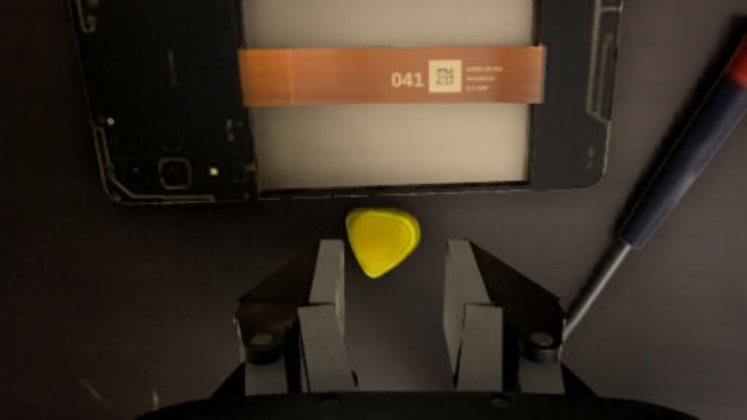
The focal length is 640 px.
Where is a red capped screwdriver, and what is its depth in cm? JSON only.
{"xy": [655, 206], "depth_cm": 20.5}
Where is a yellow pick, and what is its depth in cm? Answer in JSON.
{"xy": [375, 254], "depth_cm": 21.7}
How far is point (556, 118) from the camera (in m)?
0.196
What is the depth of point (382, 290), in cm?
22.5
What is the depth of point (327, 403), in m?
0.091
